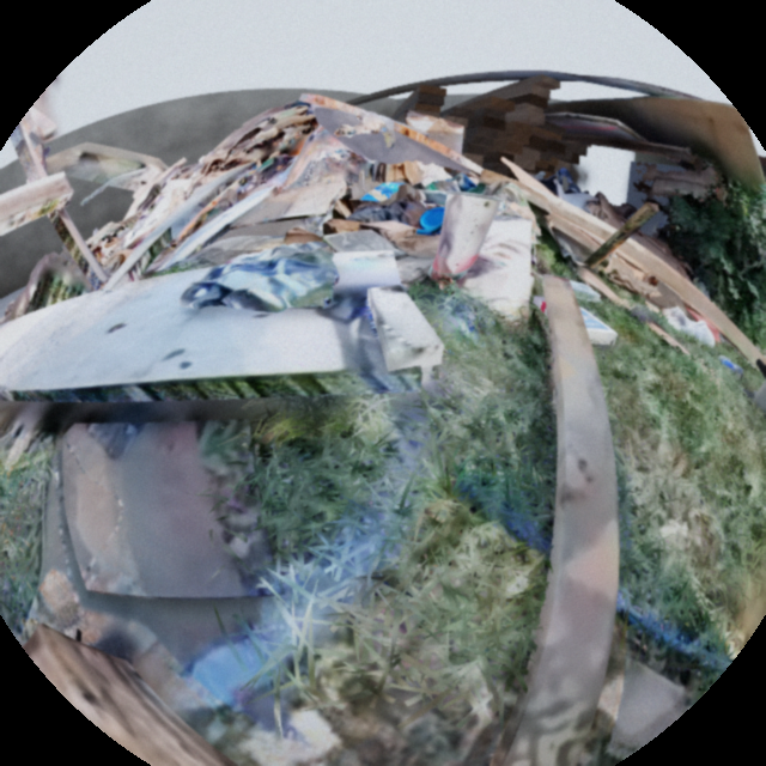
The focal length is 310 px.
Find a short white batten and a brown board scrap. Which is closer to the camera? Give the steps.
Short white batten: at (415, 334), depth: about 14.8 cm
Brown board scrap: at (103, 494), depth: about 12.4 cm
Depths: 12.4 < 14.8
Closer: brown board scrap
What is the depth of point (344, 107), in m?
0.48
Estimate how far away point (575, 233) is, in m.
0.51
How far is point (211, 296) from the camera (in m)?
0.20
